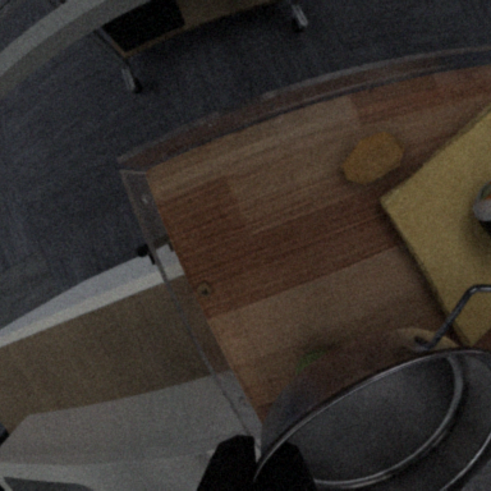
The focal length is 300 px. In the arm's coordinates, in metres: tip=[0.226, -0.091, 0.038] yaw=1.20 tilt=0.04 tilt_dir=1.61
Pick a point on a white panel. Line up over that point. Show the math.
White panel: pixel (104, 294)
Where the gripper would land: (257, 362)
Error right in the image: about -0.150 m
Error up in the image: about -0.004 m
Image right, in the arm's axes = (cos(yaw), sin(yaw)) = (cos(1.20), sin(1.20)) = (0.362, 0.932)
Image up, in the arm's axes = (-sin(yaw), cos(yaw)) = (-0.932, 0.362)
Move = error right * image right + error up * image up = -0.150 * (0.362, 0.932) + (-0.004) * (-0.932, 0.362) = (-0.051, -0.141) m
New position = tip + move = (0.226, -0.091) + (-0.051, -0.141) = (0.175, -0.232) m
Length of the move = sqrt((-0.051)^2 + (-0.141)^2) = 0.150 m
Lined up already (within 0.02 m)? 0.150 >= 0.02, so no
